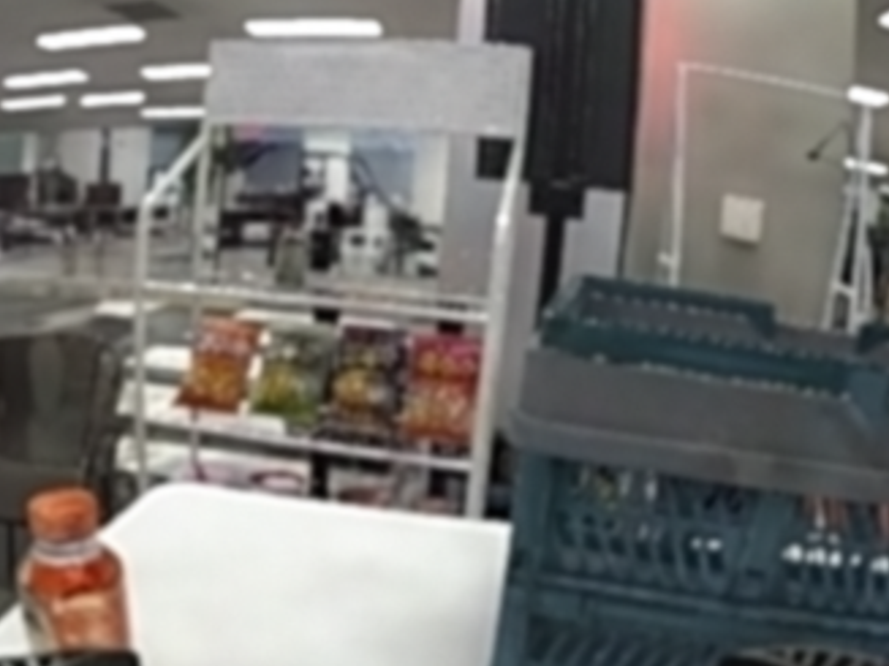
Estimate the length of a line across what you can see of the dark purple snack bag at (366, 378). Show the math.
Physical size ≈ 22.2 cm
Edge pixels: (358, 429), (375, 326)
Size in pixels = √((375 - 358)² + (429 - 326)²) = 104 px
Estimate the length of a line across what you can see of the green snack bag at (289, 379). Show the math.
Physical size ≈ 21.7 cm
Edge pixels: (281, 417), (303, 321)
Size in pixels = √((303 - 281)² + (417 - 321)²) = 98 px
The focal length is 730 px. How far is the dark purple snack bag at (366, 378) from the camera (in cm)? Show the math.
Depth = focal length × physical size / size in pixels = 730 × 22.2 / 104 = 155.8 cm
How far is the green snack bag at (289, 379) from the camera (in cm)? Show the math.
Depth = focal length × physical size / size in pixels = 730 × 21.7 / 98 = 161.6 cm
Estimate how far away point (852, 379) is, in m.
0.30
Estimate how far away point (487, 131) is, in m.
1.41
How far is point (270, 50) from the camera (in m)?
1.43
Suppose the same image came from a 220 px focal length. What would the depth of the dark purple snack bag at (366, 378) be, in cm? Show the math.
Depth = focal length × physical size / size in pixels = 220 × 22.2 / 104 = 47.0 cm
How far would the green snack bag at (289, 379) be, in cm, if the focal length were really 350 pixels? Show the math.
Depth = focal length × physical size / size in pixels = 350 × 21.7 / 98 = 77.5 cm
